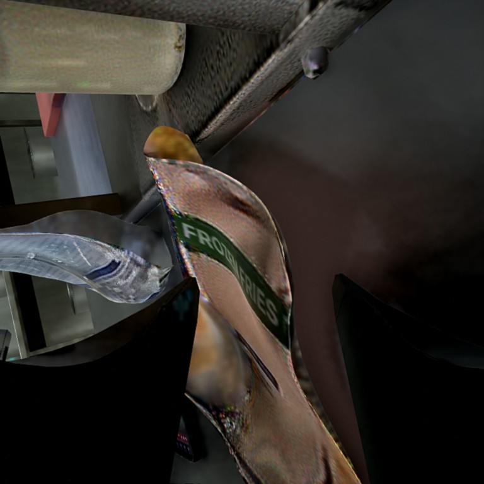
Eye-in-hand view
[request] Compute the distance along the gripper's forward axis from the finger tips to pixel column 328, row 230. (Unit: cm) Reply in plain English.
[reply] The remaining forward travel before the fingers are even with pixel column 328, row 230 is 2.7 cm.
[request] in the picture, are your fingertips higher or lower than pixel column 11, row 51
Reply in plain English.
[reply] In the picture, the fingertips appear lower than pixel column 11, row 51.
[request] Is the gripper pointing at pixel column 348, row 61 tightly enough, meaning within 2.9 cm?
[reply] no
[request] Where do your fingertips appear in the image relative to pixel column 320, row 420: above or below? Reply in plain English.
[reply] In the image, the fingertips are above pixel column 320, row 420.
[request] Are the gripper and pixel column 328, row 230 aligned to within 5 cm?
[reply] yes
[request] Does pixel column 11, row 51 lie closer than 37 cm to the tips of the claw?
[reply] yes
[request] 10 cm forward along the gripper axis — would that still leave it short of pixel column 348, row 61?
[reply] no
